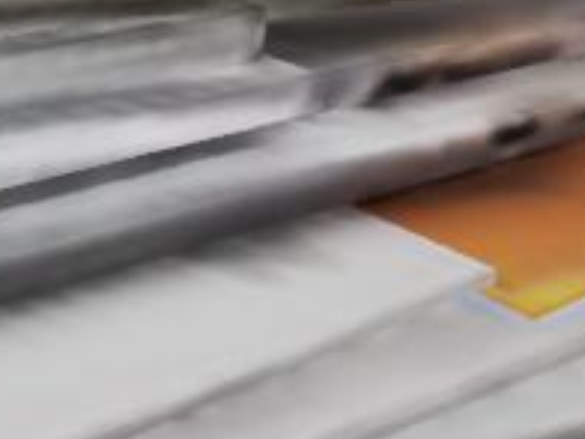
Prompt: For this image, determine the depth of the point at x=64, y=398.
Response: around 165 mm

Prompt: What distance separates the point at x=240, y=267 from the camera?
Response: around 201 mm

Prompt: Distance from camera to the point at x=580, y=228: does it exceed 140 mm? Reply YES or NO.
Response: YES

Prompt: distance camera the point at x=261, y=76
Response: around 217 mm

